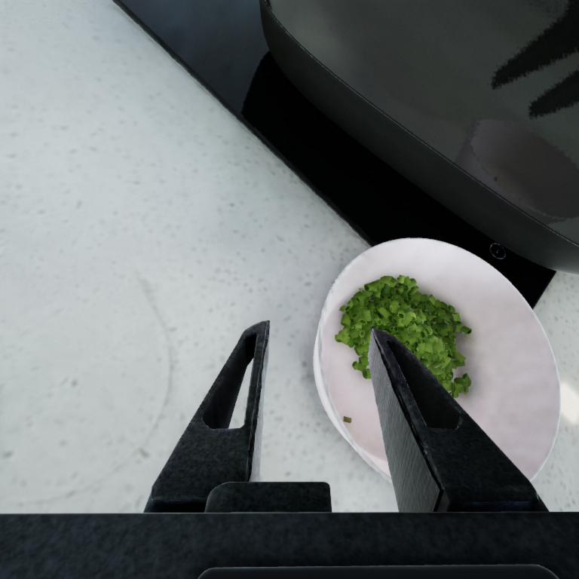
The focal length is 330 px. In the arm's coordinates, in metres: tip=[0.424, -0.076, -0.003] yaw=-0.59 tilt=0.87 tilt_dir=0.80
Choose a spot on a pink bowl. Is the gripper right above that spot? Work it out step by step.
Pink bowl: at (500, 319)
Spot straight below the gripper: (281, 363)
Gap right in the image ≈ 0.115 m
Gap up in the image ≈ 0.023 m
Image right, in the arm's axes = (cos(yaw), sin(yaw)) = (cos(-0.59), sin(-0.59)) = (0.831, -0.556)
Image up, in the arm's axes = (-sin(yaw), cos(yaw)) = (0.556, 0.831)
Move = gap right × image right + gap up × image up = 0.115 × (0.831, -0.556) + 0.023 × (0.556, 0.831) = (0.108, -0.045) m
Goal = tip + move = (0.424, -0.076) + (0.108, -0.045) = (0.532, -0.121) m
Distance to move = √(0.108² + (-0.045)²) = 0.117 m
Lined up (within 0.02 m)? 0.117 ≥ 0.02, so no
